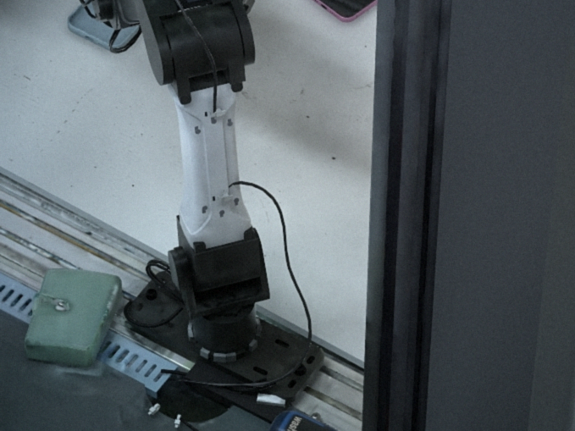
[request] Tell me if the light green case seen at <76, 306> is wider than 0.1m. Yes or no?
[reply] no
[request] Where along the depth axis is the light green case seen at <76, 306>, counting from the camera? (Unit: m) Round it.
[reply] approximately 3.1m
